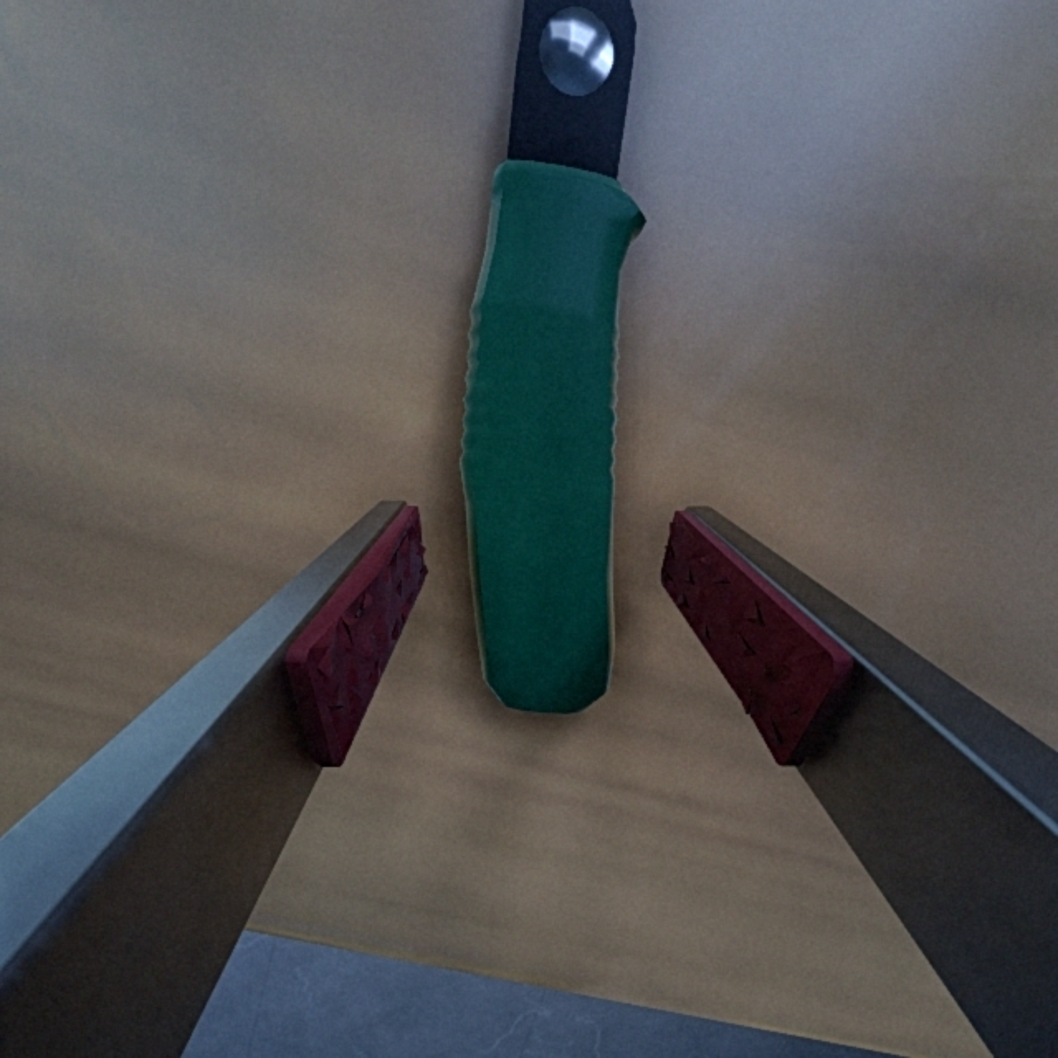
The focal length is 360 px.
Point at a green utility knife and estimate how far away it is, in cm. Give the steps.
Position in the image: (511, 453)
Opposite edges: (469, 347), (617, 358)
Size in the image = sqrt((617 - 469)^2 + (358 - 347)^2) = 148 px
True size: about 2.8 cm
Depth = focal length * true size / size in the image = 360 * 2.8 / 148 = 6.8 cm
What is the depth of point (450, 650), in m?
0.094
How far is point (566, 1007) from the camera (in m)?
1.085
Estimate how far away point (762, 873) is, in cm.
10.8
